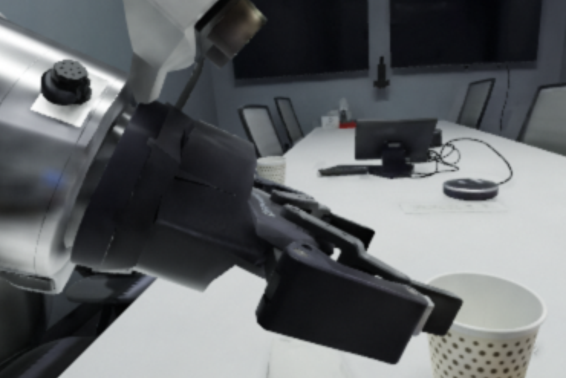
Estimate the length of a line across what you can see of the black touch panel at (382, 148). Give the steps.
Physical size ≈ 26.2 cm
Edge pixels: (355, 148), (429, 148)
Size in pixels = 429 − 355 = 74 px
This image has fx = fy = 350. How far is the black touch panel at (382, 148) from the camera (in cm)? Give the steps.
Distance from the camera = focal length × physical size ÷ size in pixels = 350 × 26.2 ÷ 74 = 123.9 cm
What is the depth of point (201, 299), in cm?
50.5
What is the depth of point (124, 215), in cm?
11.9
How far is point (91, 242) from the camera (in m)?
0.12
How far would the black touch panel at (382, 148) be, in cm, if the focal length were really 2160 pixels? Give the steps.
Distance from the camera = focal length × physical size ÷ size in pixels = 2160 × 26.2 ÷ 74 = 764.8 cm
